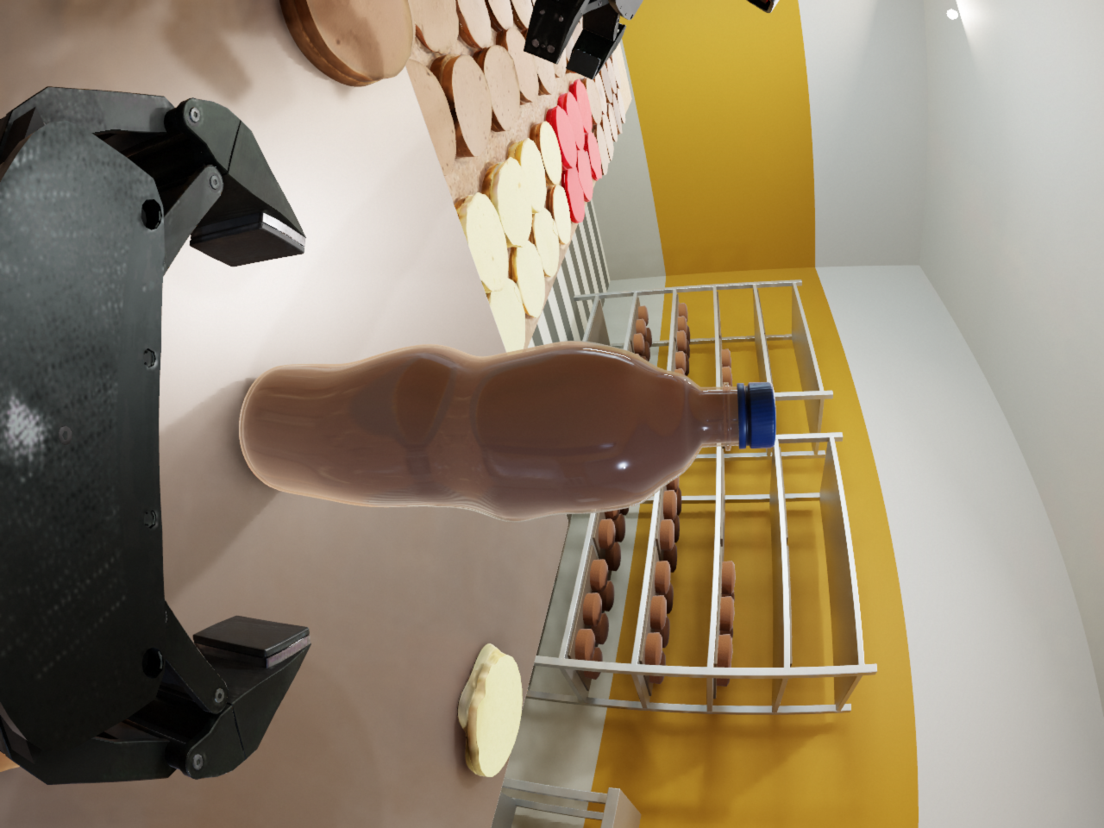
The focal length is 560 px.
Would you say the brown syrup bottle at column 559, row 426 is wider than 50 millimeters?
A: Yes
B: No

A

